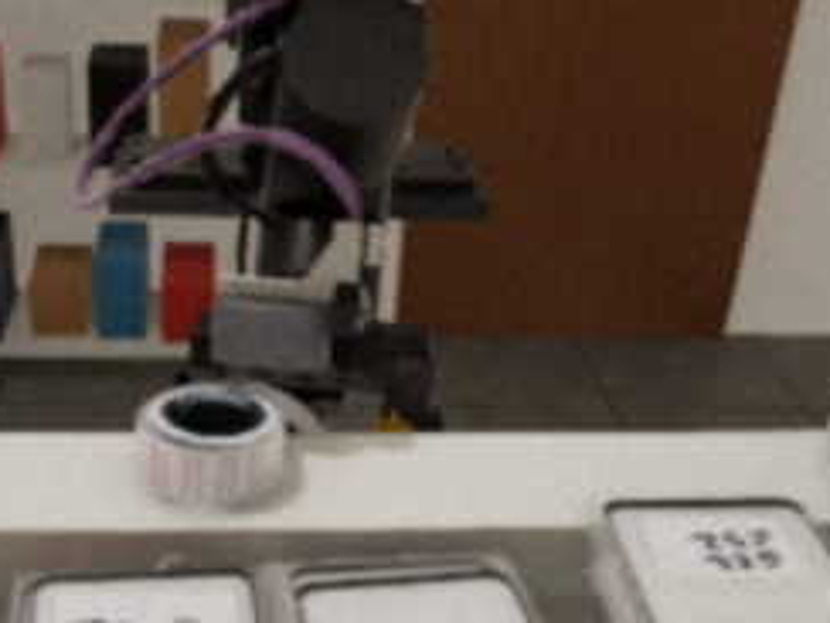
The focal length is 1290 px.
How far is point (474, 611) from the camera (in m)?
0.41
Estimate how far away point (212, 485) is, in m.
0.44
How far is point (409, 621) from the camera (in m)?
0.40
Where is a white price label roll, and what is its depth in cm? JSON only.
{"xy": [188, 440], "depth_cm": 44.1}
